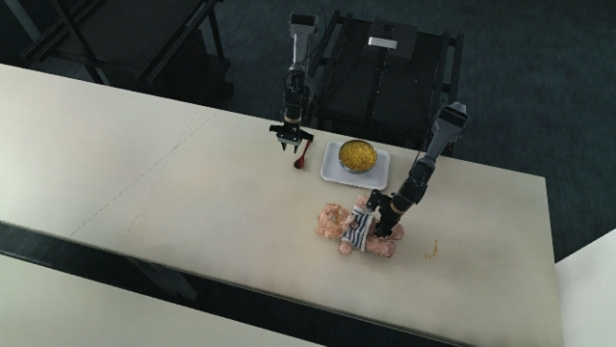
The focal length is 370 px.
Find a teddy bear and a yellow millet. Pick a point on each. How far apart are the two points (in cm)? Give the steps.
Teddy bear: pixel (353, 232), depth ~ 123.7 cm
Yellow millet: pixel (358, 163), depth ~ 141.2 cm
Difference across the image ~ 24.1 cm
Depth difference = 141.2 - 123.7 = 17.5 cm
Straight-line distance = sqrt(difference across the image**2 + depth difference**2) = sqrt(24.1**2 + 17.5**2) = 29.8 cm
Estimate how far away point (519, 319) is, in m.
1.168
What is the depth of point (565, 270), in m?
1.206
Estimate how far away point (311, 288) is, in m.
1.210
